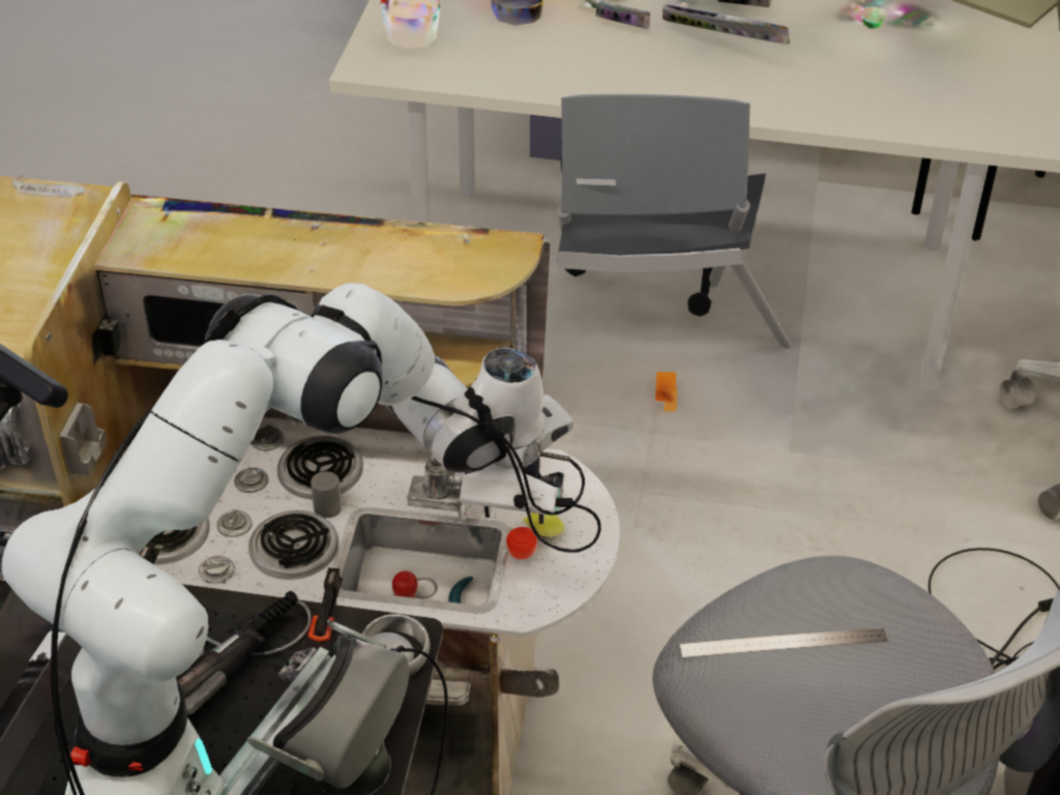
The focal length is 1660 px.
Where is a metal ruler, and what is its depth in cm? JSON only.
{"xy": [800, 642], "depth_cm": 251.1}
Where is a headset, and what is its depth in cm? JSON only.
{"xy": [334, 742], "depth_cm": 193.6}
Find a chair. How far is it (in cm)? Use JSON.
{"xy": [872, 707], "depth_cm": 242.3}
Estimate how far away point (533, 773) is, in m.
2.894
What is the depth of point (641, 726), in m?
2.971
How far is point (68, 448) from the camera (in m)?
2.306
